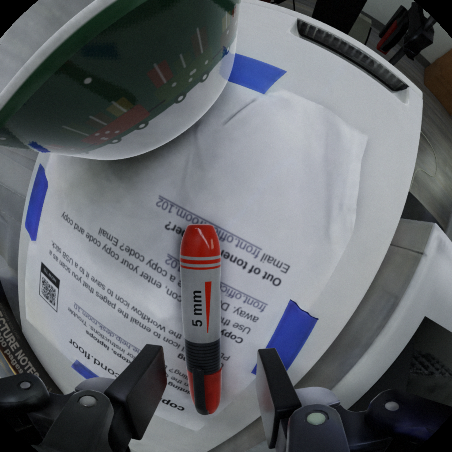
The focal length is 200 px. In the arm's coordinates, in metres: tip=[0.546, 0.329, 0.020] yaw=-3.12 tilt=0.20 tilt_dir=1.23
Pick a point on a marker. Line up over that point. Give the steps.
Marker: at (195, 242)
Going straight down, the gripper lands at: (216, 333)
Gap right in the image ≈ -0.009 m
Gap up in the image ≈ 0.051 m
Image right, in the arm's axes = (cos(yaw), sin(yaw)) = (cos(-3.12), sin(-3.12)) = (-1.000, -0.022)
Image up, in the arm's axes = (-sin(yaw), cos(yaw)) = (0.022, -1.000)
Move = gap right × image right + gap up × image up = -0.009 × (-1.000, -0.022) + 0.051 × (0.022, -1.000) = (0.010, -0.051) m
Goal = tip + move = (0.546, 0.329) + (0.010, -0.051) = (0.556, 0.278) m
Length of the move = √(0.010² + (-0.051)²) = 0.052 m
Lined up before moving (within 0.02 m)? 0.052 ≥ 0.02, so no
